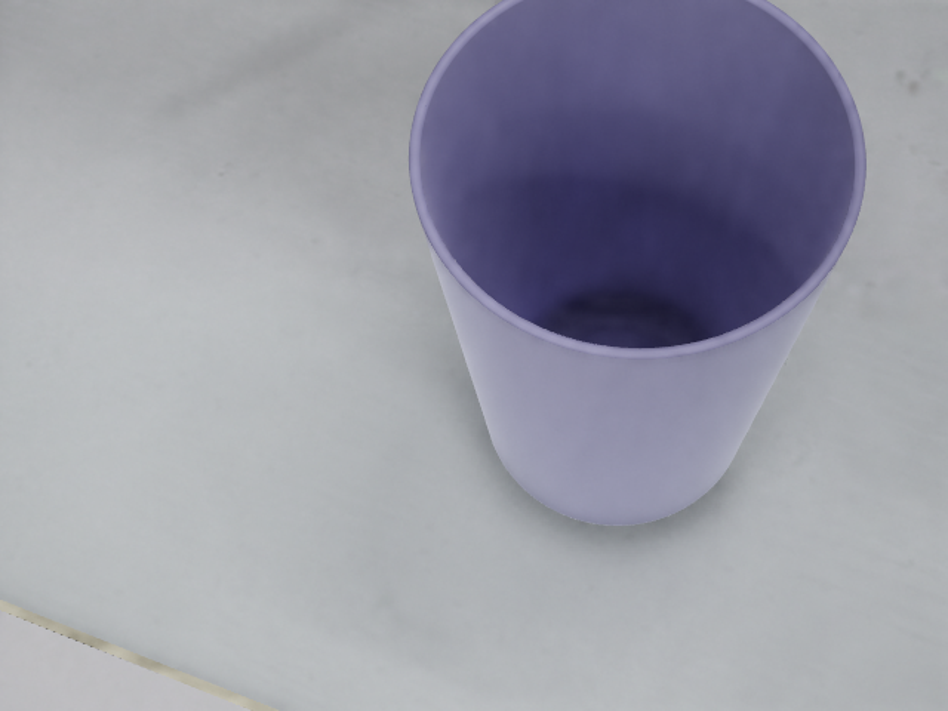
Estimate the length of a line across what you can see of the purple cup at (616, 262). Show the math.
Real size ≈ 7.3 cm
Opposite edges: (434, 262), (836, 262)
Apparent size = 836 - 434 = 402 px
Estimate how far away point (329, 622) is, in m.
0.459
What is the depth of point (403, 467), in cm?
47.5
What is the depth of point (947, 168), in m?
0.505
